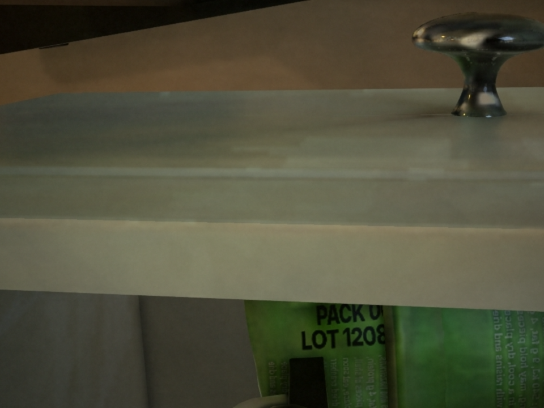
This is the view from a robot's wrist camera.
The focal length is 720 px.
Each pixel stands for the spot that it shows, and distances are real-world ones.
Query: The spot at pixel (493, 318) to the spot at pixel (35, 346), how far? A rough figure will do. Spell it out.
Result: eleven centimetres
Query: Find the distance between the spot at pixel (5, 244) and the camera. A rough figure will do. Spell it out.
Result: eleven centimetres
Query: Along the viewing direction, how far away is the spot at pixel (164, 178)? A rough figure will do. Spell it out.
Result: eleven centimetres
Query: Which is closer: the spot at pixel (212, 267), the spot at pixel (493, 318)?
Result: the spot at pixel (212, 267)
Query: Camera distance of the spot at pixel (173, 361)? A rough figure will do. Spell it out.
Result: twenty-five centimetres
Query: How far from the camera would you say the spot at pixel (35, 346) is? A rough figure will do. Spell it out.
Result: eighteen centimetres
